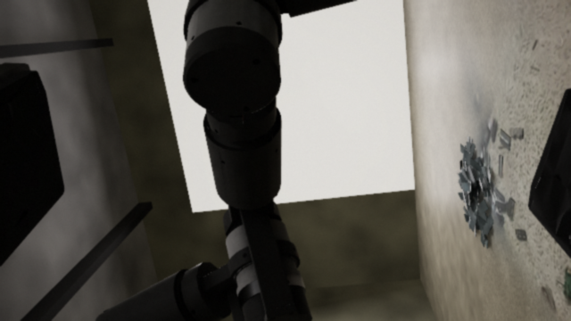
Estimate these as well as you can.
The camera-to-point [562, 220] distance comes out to 75 millimetres.
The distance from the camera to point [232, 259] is 468 millimetres.
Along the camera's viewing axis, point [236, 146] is 369 millimetres out.
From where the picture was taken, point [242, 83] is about 275 millimetres away.
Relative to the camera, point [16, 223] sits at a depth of 70 millimetres.
